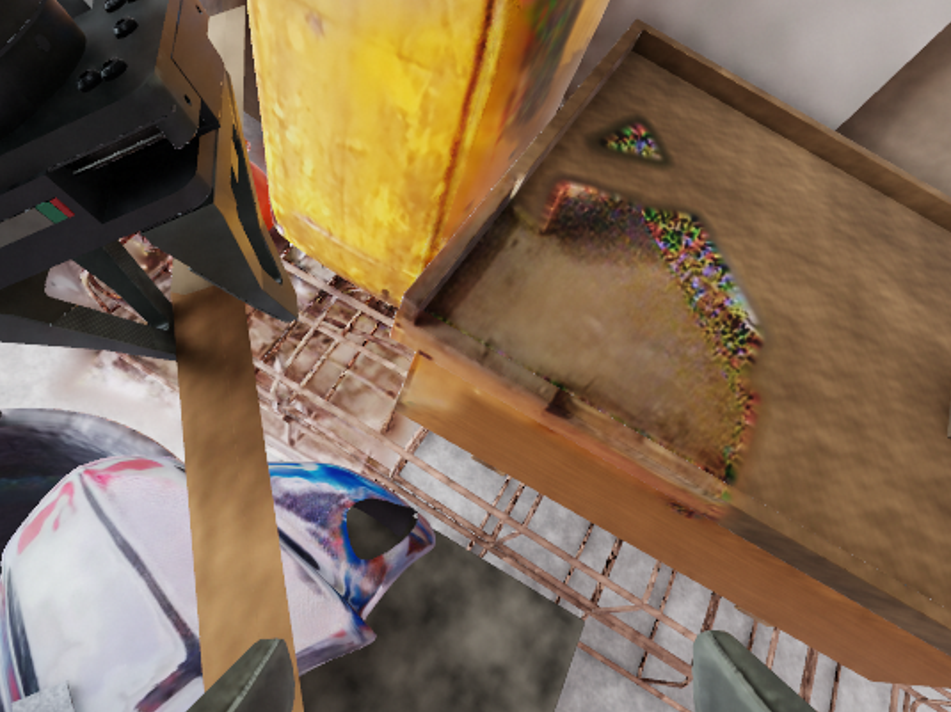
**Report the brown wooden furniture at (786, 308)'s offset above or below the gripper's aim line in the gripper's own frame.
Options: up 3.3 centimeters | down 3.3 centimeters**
down 3.3 centimeters

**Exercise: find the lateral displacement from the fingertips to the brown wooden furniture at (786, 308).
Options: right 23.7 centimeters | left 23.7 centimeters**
right 23.7 centimeters

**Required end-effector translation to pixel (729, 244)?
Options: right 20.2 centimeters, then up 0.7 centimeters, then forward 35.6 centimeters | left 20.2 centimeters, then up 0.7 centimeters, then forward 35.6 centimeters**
right 20.2 centimeters, then up 0.7 centimeters, then forward 35.6 centimeters

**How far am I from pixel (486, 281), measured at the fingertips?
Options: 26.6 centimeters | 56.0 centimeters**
26.6 centimeters

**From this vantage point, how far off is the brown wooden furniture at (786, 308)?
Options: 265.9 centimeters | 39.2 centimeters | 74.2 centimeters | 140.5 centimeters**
39.2 centimeters

